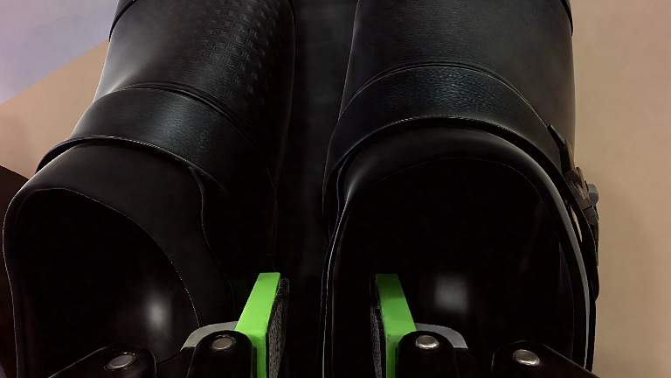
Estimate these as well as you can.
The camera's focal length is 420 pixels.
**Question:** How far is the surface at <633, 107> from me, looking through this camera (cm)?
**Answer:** Approx. 28.9cm

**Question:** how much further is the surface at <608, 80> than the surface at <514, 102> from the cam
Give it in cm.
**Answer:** Approx. 18.9cm

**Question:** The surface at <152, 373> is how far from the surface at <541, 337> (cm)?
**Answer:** Approx. 12.0cm

